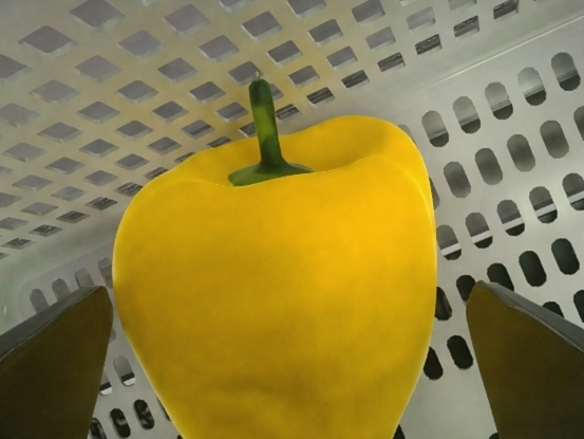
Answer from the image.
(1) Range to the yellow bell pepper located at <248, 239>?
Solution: 0.113 metres
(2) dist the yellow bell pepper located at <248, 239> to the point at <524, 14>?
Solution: 0.100 metres
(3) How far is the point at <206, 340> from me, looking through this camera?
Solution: 0.120 metres
